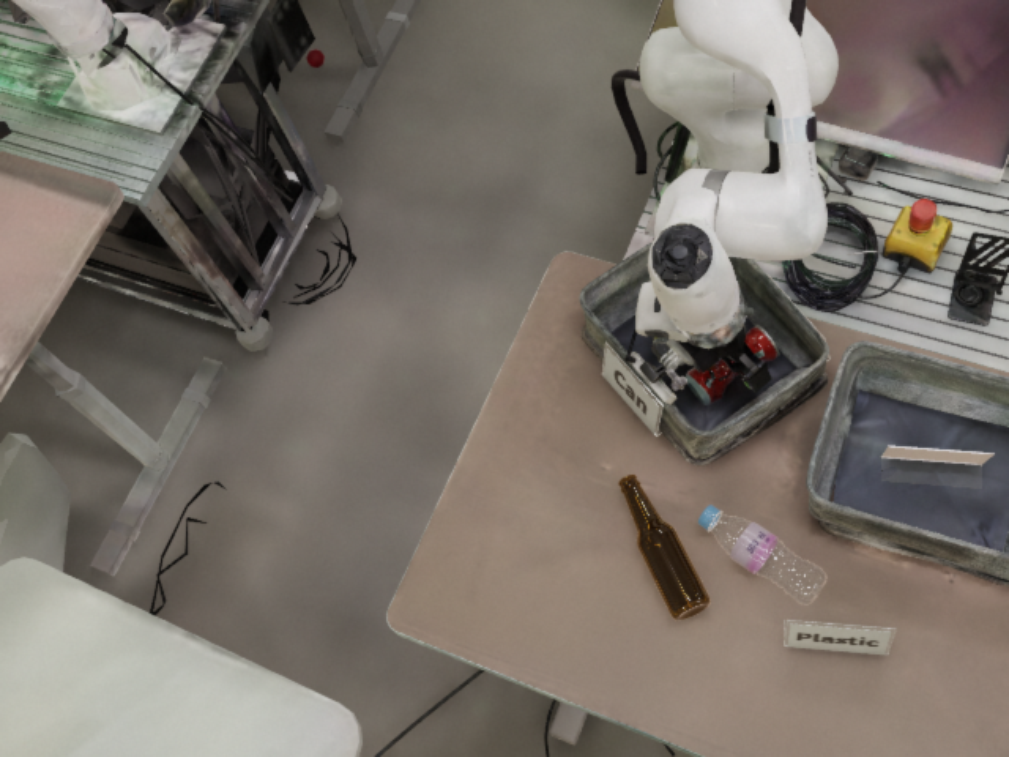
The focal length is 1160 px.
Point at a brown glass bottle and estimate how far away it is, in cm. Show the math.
Pixel: (661, 552)
Edges: (625, 476), (694, 614)
Apparent size = sqrt((694 - 625)**2 + (614 - 476)**2) = 154 px
Actual size ~ 19.5 cm
Distance = focal length * actual size / apparent size = 1160 * 19.5 / 154 = 146.9 cm
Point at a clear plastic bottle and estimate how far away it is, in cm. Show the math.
Pixel: (793, 573)
Edges: (712, 520), (819, 591)
Apparent size = sqrt((819 - 712)**2 + (591 - 520)**2) = 128 px
Actual size ~ 15.4 cm
Distance = focal length * actual size / apparent size = 1160 * 15.4 / 128 = 139.6 cm
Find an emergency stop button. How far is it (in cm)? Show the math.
Pixel: (923, 224)
Edges: (900, 272), (934, 204)
Apparent size = sqrt((934 - 900)**2 + (272 - 204)**2) = 76 px
Actual size ~ 11.6 cm
Distance = focal length * actual size / apparent size = 1160 * 11.6 / 76 = 177.1 cm
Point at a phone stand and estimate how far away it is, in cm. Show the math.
Pixel: (965, 292)
Edges: (955, 273), (1003, 283)
Apparent size = sqrt((1003 - 955)**2 + (283 - 273)**2) = 49 px
Actual size ~ 6.8 cm
Distance = focal length * actual size / apparent size = 1160 * 6.8 / 49 = 161.0 cm
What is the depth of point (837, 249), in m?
1.798
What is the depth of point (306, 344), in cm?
273.6
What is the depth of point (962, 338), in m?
1.700
